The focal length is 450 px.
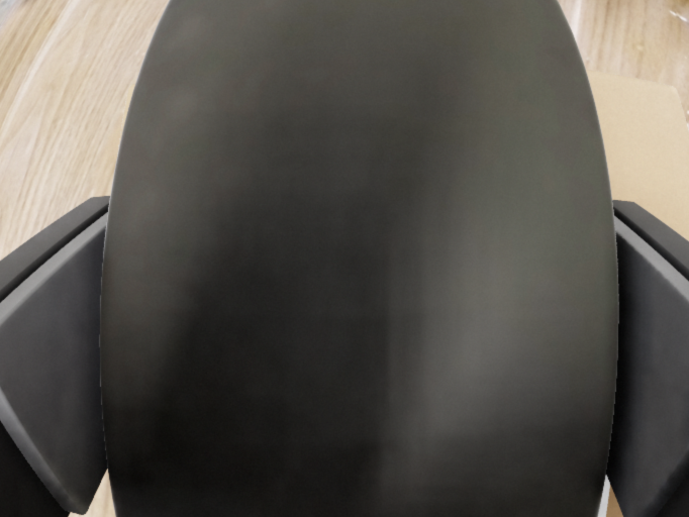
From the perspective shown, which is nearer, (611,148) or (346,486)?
(346,486)

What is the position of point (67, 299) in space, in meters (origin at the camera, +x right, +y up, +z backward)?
(-0.032, -0.004, -0.044)

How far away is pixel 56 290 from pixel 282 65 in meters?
0.036

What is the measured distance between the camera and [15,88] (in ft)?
0.670

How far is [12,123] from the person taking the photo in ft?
0.657

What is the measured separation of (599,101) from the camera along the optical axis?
93 mm

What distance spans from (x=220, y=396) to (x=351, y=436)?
1.4cm

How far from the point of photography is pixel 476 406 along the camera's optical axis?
0.041 m

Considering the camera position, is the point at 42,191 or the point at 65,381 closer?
the point at 65,381

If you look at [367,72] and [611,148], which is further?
[611,148]

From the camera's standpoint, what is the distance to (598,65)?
186mm

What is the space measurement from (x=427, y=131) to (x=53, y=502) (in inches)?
2.39

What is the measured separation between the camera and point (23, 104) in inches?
7.94

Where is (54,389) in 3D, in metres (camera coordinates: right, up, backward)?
(-0.032, -0.014, -0.040)

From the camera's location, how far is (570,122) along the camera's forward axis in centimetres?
4.7

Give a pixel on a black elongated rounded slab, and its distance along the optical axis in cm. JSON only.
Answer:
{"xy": [437, 513], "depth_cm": 4.0}

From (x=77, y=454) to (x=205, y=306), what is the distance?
0.025 metres

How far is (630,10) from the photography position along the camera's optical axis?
0.191m
